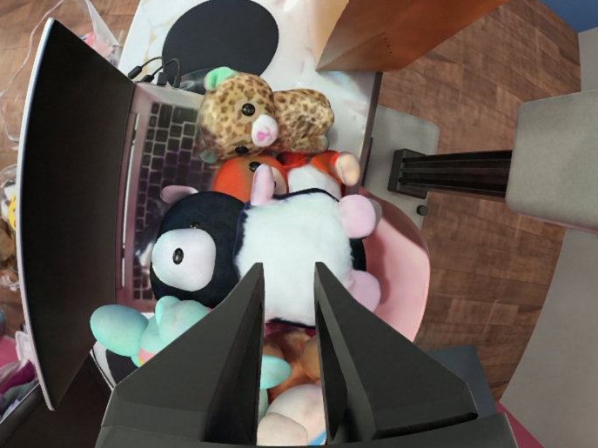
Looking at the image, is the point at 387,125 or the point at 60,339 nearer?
the point at 60,339

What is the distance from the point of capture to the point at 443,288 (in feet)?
4.672

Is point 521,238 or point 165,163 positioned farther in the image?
point 521,238

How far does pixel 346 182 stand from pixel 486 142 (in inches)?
51.31

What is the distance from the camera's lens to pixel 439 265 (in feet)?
4.591

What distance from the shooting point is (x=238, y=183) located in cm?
37.2

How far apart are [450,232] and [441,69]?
79.5 cm

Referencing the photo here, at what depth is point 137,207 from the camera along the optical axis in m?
0.375

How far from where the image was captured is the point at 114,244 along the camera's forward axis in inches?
14.28

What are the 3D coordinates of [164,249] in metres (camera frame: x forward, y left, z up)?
(0.259, 0.120, -0.022)

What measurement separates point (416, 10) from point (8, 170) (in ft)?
4.778

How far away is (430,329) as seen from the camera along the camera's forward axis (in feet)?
4.775

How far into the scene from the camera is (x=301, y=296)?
27.7 cm

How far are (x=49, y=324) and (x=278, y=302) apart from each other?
0.703 ft

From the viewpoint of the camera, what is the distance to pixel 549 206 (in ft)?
0.954

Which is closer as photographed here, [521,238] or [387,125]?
[387,125]

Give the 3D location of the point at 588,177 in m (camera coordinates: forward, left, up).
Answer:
(0.232, -0.318, 0.053)
